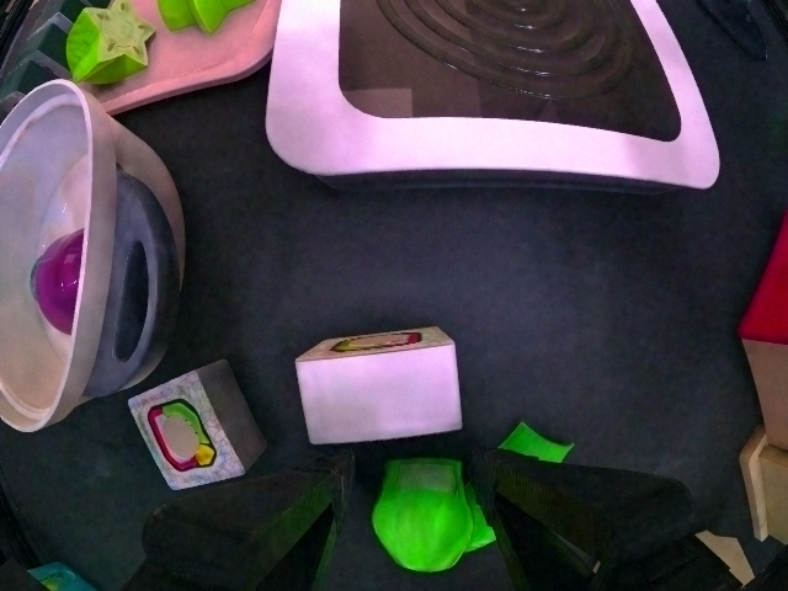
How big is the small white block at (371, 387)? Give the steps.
Real size ≈ 3.6 cm
Edges: (300, 396), (457, 377)
Size in the image = √((457 - 300)² + (396 - 377)²) = 158 px
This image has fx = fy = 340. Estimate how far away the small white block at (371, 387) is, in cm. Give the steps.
Distance = focal length · real size / size in the image = 340 · 3.6 / 158 = 7.7 cm
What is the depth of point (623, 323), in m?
0.111
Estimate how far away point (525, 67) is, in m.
0.076
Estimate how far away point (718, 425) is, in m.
0.110
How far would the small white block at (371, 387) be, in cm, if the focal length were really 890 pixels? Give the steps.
Distance = focal length · real size / size in the image = 890 · 3.6 / 158 = 20.3 cm
